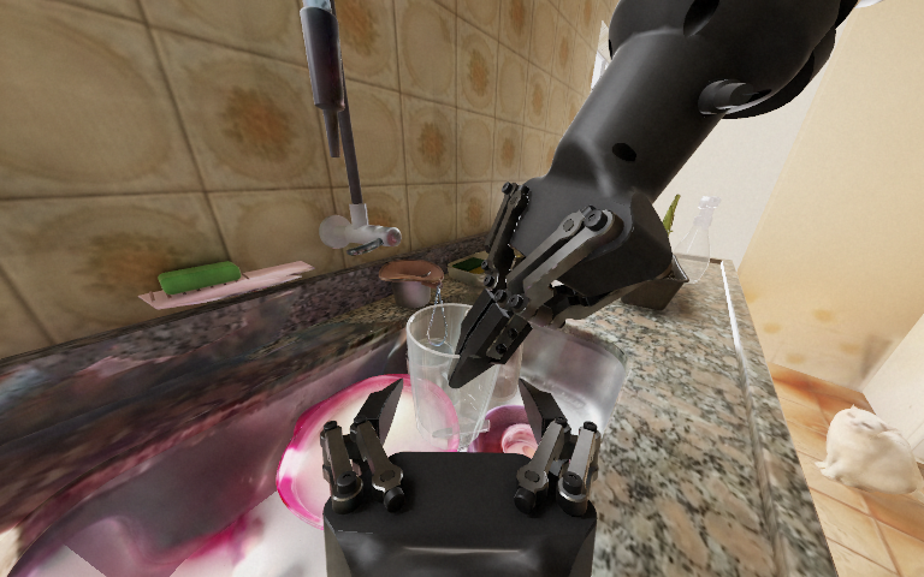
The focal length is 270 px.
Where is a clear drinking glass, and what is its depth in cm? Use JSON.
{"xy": [430, 382], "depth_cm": 16.4}
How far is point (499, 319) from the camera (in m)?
0.128
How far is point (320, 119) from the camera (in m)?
0.387
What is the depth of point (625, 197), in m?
0.091
